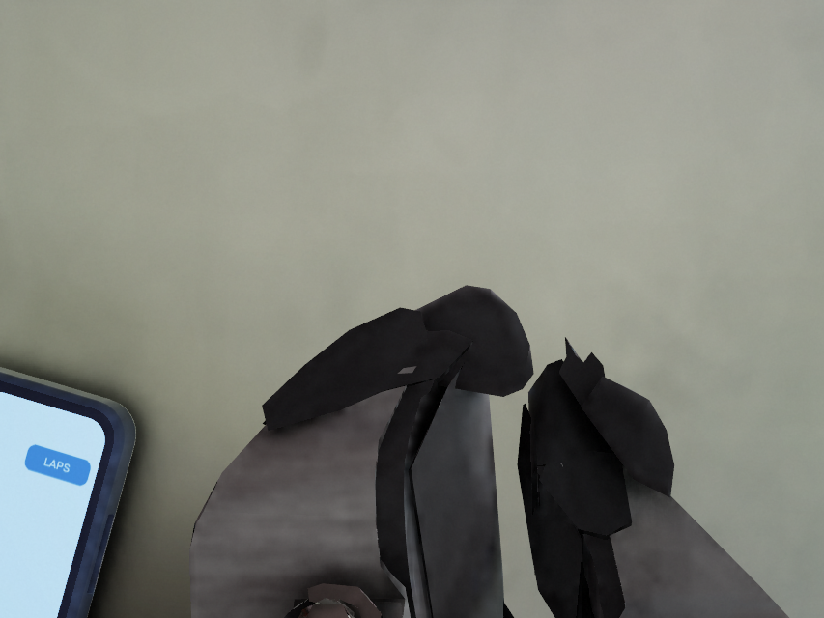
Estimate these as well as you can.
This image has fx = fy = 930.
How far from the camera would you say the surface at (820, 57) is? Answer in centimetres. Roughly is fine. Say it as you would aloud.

twenty-four centimetres

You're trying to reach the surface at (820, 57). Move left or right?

right

